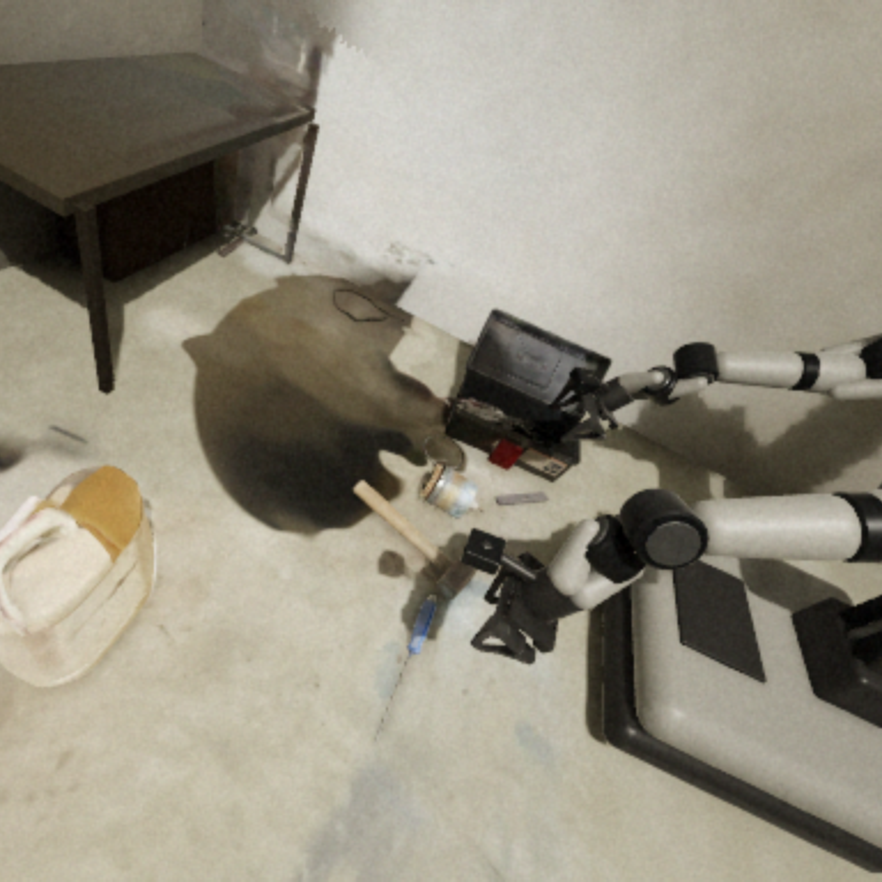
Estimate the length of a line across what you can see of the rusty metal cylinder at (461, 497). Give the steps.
Real span ≈ 15.0 cm
Opposite edges: (427, 477), (484, 511)
Span in pixels = √((484 − 427)² + (511 − 477)²) = 66 px
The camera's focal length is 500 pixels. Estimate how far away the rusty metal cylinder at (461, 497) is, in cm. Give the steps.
Distance = focal length × real span ÷ span in pixels = 500 × 15.0 ÷ 66 = 113.6 cm
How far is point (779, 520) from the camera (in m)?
0.446
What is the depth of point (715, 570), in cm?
93.4
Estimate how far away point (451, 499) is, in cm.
103.8
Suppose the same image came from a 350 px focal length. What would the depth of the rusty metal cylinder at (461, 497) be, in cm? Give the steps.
Distance = focal length × real span ÷ span in pixels = 350 × 15.0 ÷ 66 = 79.5 cm
